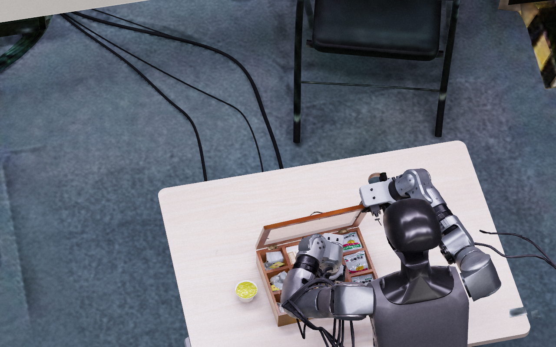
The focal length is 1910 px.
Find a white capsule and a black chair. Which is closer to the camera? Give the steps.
White capsule: at (249, 291), depth: about 454.2 cm
Black chair: at (365, 18), depth: about 538.3 cm
Comparison: 454.2 < 538.3
Answer: white capsule
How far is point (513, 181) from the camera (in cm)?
557.7
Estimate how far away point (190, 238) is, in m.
4.676
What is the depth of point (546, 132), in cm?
569.1
